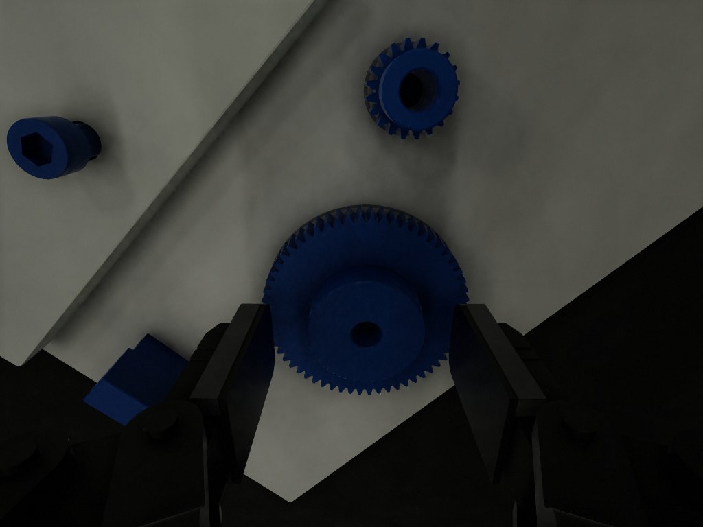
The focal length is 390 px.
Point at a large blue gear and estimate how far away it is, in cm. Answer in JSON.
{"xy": [384, 307], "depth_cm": 10.4}
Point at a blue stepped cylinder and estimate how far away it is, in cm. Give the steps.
Pixel: (33, 148)
Edge pixels: (51, 116), (57, 177)
Size in the image = √((57 − 51)² + (177 − 116)²) = 61 px
Actual size ≈ 1.3 cm
Distance from the camera = focal length × actual size ÷ size in the image = 390 × 1.3 ÷ 61 = 8.3 cm
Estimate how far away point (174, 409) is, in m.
0.066
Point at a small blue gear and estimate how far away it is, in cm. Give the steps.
Pixel: (443, 81)
Edge pixels: (383, 125), (440, 52)
Size in the image = √((440 − 383)² + (125 − 52)²) = 93 px
Actual size ≈ 2.1 cm
Distance from the camera = focal length × actual size ÷ size in the image = 390 × 2.1 ÷ 93 = 8.8 cm
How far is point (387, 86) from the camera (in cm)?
8.2
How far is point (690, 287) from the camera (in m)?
0.133
